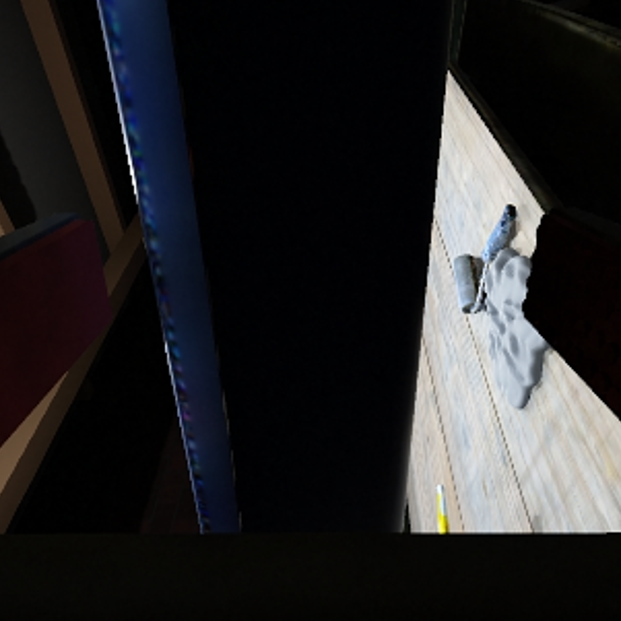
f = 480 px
How far are the pincers' tips from the surface at x=574, y=415 (cm)? Number only. 43.9
